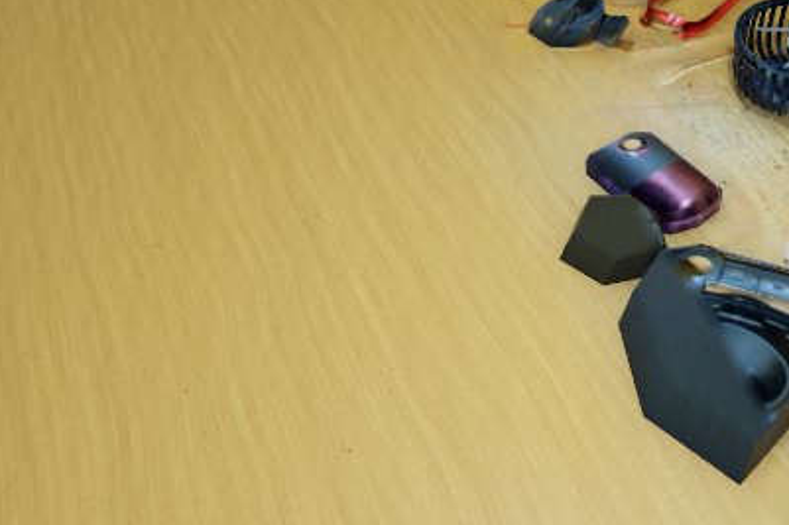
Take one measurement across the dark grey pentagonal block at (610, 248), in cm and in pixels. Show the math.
Physical size ≈ 4.0 cm
Edges: (593, 278), (639, 202)
Size in the image = √((639 - 593)² + (278 - 202)²) = 89 px
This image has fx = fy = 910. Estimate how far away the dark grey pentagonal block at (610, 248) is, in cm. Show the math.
Depth = focal length × physical size / size in the image = 910 × 4.0 / 89 = 40.9 cm
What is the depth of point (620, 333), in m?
0.367
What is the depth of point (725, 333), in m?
0.340
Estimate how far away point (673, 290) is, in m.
0.356
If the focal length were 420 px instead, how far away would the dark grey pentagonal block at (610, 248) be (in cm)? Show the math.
Depth = focal length × physical size / size in the image = 420 × 4.0 / 89 = 18.9 cm
